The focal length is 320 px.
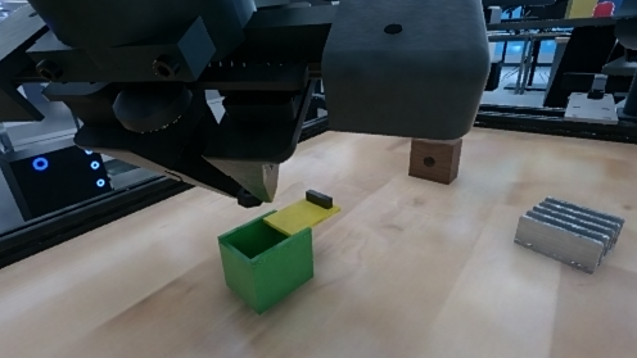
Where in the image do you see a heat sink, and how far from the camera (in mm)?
(587,249), 196 mm

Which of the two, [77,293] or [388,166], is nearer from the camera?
[77,293]

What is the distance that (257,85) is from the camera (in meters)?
0.089

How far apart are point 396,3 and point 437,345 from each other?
149 millimetres

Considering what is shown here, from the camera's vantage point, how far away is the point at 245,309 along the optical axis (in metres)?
0.179

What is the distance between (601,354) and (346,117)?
167mm

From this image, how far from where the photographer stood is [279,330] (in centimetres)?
16.6

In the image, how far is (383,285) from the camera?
19.5 centimetres

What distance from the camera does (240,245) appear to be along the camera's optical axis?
19.1 centimetres

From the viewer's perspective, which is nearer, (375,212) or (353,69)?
(353,69)

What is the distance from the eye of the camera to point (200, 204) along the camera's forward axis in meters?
0.294

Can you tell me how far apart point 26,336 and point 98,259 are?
64 mm

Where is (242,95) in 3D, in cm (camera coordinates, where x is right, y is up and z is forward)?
(-2.5, 2.7, 10.4)

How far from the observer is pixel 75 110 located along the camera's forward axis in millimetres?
111

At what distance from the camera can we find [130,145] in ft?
0.355

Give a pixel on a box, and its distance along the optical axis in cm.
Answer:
(279, 261), 17.3 cm

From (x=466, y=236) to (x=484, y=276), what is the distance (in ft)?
0.138

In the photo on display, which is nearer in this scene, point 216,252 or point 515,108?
point 216,252

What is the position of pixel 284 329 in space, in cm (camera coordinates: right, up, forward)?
(-1.8, -7.7, 16.7)
